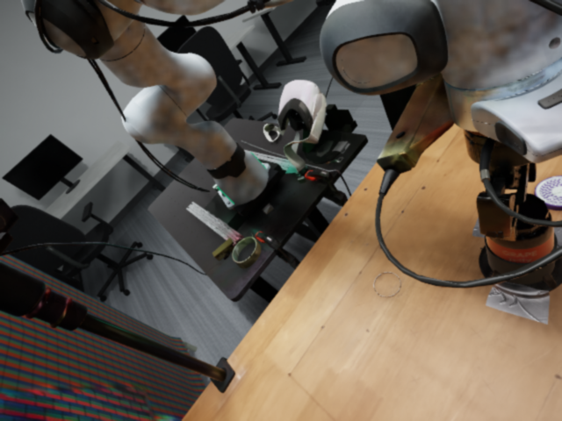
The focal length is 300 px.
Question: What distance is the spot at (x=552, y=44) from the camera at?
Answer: 0.209 meters from the camera.

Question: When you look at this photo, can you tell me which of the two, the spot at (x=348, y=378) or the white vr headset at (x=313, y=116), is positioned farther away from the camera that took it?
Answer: It would be the white vr headset at (x=313, y=116).

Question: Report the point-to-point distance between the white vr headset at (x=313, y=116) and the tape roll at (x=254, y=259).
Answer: Around 0.426 meters, point to point.

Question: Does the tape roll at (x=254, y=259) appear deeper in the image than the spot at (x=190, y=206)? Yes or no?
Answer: no

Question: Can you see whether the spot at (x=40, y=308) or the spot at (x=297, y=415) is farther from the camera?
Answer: The spot at (x=297, y=415) sits farther back.

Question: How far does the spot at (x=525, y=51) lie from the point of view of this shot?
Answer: 0.208 meters.

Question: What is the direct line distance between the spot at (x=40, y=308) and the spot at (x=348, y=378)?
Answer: It comes to 0.450 meters.

